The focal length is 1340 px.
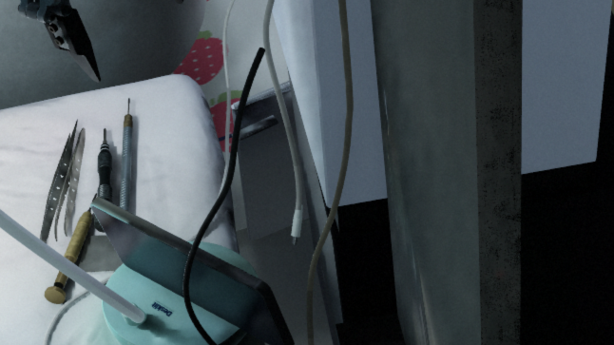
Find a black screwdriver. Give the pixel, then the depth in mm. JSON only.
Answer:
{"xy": [102, 188], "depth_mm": 1086}

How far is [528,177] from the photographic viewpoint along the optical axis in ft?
3.093

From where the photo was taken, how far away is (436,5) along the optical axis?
56.5 centimetres

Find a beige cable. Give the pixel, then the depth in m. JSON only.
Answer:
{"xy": [324, 236], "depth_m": 0.916}

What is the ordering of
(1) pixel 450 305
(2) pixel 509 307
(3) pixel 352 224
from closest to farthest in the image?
(2) pixel 509 307, (1) pixel 450 305, (3) pixel 352 224

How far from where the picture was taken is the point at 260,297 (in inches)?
34.49

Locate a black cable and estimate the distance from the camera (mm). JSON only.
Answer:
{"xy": [243, 97], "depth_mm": 813}

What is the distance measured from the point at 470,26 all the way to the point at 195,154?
2.121ft

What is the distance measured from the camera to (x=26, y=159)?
3.744 feet

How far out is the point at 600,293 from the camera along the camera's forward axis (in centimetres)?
102.8

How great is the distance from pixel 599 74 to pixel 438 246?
0.247 meters

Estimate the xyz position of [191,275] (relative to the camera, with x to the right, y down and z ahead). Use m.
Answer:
(-0.080, 0.072, 0.930)

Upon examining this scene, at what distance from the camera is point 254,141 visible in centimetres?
125.3

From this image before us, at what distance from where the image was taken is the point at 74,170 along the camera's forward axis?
111.6cm

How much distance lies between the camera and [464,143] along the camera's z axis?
55.9 cm

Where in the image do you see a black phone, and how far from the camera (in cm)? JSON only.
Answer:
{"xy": [258, 300], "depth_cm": 88.5}

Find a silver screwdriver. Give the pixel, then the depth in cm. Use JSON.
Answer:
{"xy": [127, 162], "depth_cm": 111.4}

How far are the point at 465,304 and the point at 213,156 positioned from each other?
51.3 centimetres

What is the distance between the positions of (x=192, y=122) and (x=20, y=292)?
224mm

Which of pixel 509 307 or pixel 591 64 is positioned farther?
pixel 591 64

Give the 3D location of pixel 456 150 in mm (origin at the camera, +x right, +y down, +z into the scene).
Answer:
(65, -9, 583)

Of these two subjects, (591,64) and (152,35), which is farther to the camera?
(152,35)
